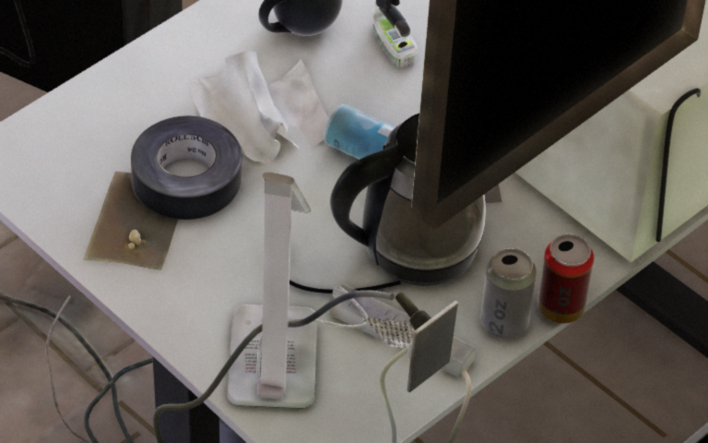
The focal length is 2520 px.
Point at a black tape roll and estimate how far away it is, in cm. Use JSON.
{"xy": [171, 131], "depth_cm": 354.0}
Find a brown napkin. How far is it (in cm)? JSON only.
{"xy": [109, 247], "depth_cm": 345.6}
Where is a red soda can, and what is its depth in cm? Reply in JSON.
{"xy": [560, 259], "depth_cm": 332.2}
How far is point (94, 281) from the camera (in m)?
3.42
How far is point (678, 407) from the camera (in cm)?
426.2
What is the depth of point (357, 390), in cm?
331.4
